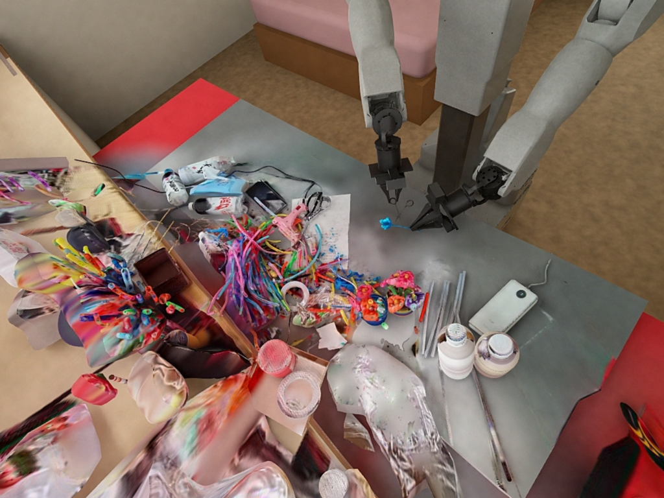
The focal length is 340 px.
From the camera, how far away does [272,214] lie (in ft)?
3.289

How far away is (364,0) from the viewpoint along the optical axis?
2.568 ft

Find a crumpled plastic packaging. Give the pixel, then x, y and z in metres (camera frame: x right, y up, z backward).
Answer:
[408, 454], at (0.141, -0.377, -0.622)

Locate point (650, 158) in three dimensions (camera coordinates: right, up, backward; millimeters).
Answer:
(1664, 472, -1772)

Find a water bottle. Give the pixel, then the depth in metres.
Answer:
(175, 185), 1.116 metres

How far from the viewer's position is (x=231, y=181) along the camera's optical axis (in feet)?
3.551

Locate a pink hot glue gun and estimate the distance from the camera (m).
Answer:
(290,228), 0.975 m

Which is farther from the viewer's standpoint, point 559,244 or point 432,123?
point 432,123

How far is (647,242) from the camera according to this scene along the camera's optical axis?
5.106 ft

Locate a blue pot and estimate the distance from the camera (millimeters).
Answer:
(369, 310), 707 millimeters

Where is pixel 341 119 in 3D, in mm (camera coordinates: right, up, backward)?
(64, 887, -2329)

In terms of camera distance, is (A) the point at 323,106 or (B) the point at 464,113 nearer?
(B) the point at 464,113

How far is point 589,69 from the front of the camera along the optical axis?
2.232ft

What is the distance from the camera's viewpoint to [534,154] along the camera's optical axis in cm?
75.6

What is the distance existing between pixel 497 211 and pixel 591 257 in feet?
1.706

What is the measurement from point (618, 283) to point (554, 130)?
1.146m

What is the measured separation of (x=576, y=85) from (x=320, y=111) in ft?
6.322

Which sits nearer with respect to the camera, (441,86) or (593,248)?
(441,86)

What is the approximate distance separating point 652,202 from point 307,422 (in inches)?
77.90

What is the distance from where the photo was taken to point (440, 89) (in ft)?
3.532

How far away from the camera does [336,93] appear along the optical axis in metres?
2.479
